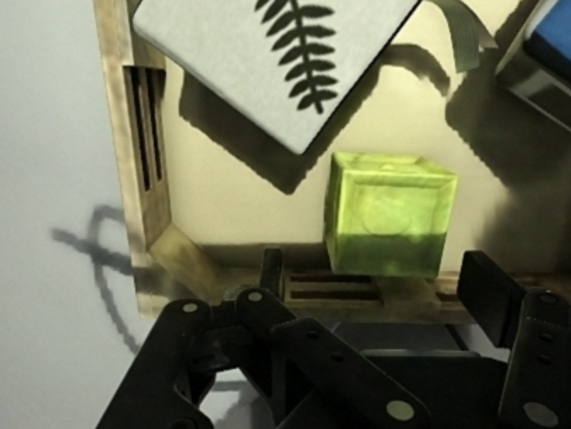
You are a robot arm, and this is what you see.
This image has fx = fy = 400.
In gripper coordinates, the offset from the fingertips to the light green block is 2.7 cm to the right, 1.2 cm up and 2.7 cm forward.
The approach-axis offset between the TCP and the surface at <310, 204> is 7.6 cm.
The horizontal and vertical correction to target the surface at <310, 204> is 2.0 cm to the left and 0.2 cm up.
